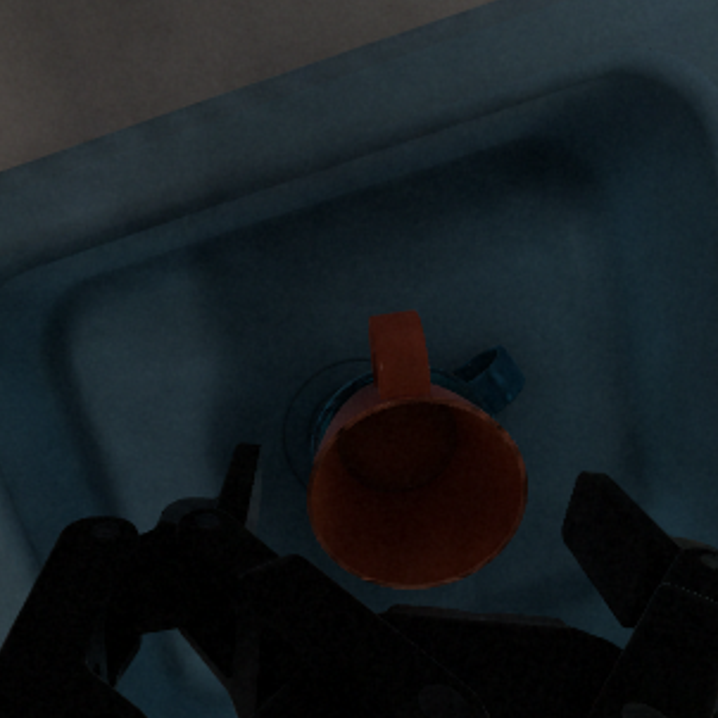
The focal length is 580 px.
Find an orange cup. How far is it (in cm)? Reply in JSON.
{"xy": [441, 474], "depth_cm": 19.5}
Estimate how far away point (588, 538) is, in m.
0.147
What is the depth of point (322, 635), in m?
0.080
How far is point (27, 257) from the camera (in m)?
0.140
